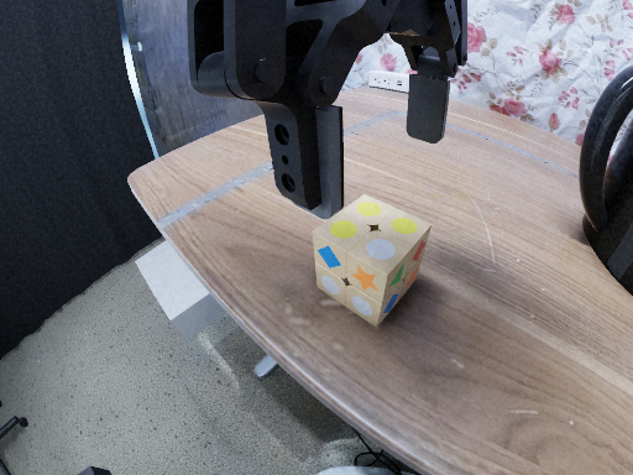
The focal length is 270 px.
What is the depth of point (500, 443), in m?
0.091
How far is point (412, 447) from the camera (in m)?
0.100
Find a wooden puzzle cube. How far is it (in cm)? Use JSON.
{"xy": [367, 239], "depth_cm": 14.2}
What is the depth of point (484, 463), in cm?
8.5
